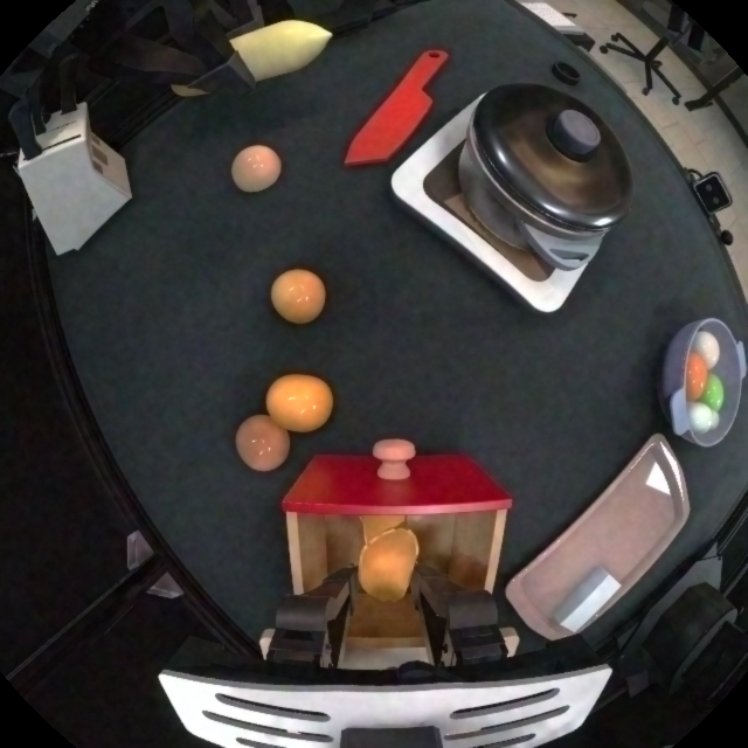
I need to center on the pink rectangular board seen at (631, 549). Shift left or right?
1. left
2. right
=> 2. right
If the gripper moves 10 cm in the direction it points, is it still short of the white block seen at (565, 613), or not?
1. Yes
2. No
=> 2. No
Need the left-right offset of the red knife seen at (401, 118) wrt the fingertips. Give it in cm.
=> Right: 1.9 cm.
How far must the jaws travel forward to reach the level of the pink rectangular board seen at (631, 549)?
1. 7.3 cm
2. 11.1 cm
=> 1. 7.3 cm
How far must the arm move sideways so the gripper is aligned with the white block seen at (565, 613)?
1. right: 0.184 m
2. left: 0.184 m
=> 1. right: 0.184 m
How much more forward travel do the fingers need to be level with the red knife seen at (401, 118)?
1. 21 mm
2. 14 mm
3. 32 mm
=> 3. 32 mm
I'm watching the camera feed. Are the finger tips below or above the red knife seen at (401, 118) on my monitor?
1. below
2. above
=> 1. below
